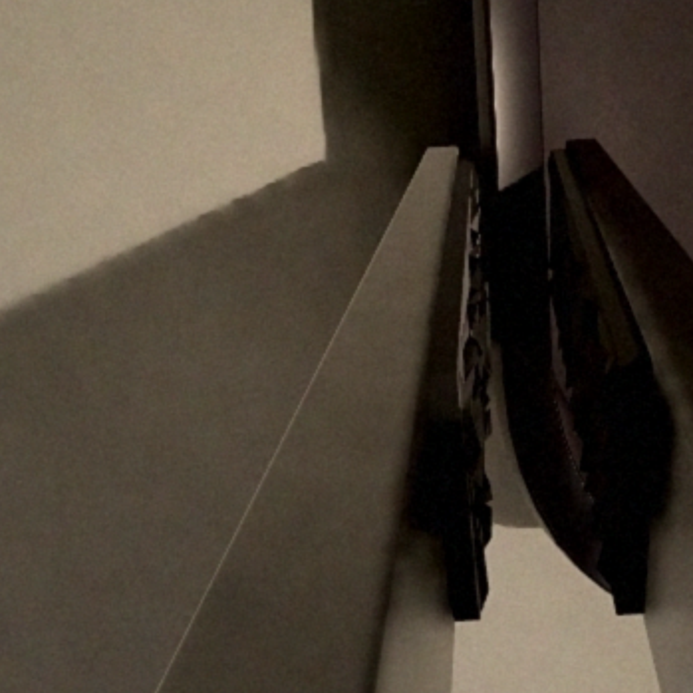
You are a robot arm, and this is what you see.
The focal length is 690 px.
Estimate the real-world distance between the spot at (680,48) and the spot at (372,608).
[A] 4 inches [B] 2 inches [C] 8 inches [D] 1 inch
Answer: [A] 4 inches
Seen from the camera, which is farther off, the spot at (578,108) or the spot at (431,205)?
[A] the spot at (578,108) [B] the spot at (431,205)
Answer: [A] the spot at (578,108)
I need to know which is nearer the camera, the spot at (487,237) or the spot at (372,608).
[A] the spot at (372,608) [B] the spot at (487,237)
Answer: [A] the spot at (372,608)
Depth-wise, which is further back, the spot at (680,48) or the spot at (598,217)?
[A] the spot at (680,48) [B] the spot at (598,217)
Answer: [A] the spot at (680,48)
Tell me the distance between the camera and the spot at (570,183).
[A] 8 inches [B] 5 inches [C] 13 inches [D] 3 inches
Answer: [D] 3 inches
